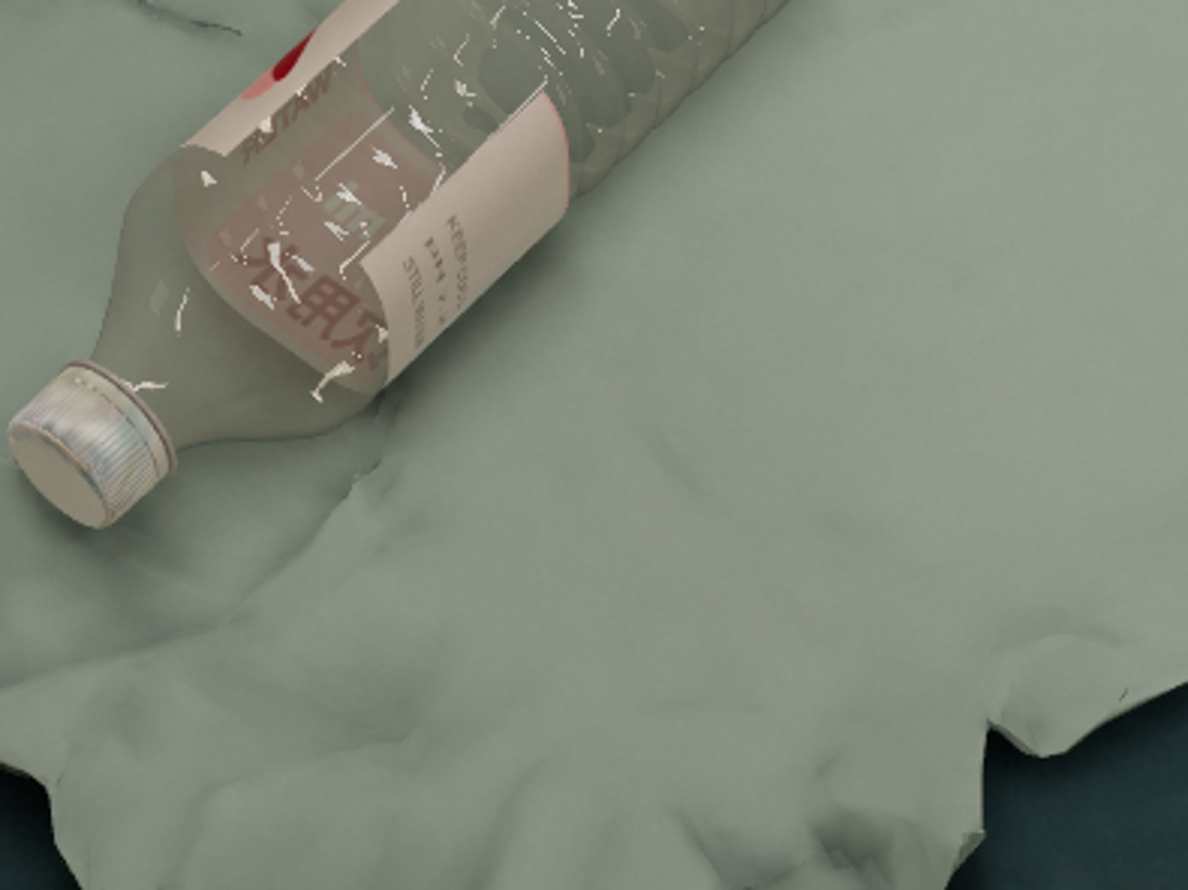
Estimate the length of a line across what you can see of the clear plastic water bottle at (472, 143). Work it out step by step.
True size ≈ 6.8 cm
Endpoints: (340, 6), (553, 227)
Size in pixels = √((553 - 340)² + (227 - 6)²) = 307 px
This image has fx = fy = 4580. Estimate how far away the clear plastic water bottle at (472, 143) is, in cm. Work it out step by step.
Depth = focal length × true size / size in pixels = 4580 × 6.8 / 307 = 101.4 cm
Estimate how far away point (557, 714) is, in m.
0.958
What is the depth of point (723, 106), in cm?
106.6
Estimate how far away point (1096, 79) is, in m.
1.077
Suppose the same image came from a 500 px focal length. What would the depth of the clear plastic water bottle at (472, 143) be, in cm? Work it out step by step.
Depth = focal length × true size / size in pixels = 500 × 6.8 / 307 = 11.1 cm
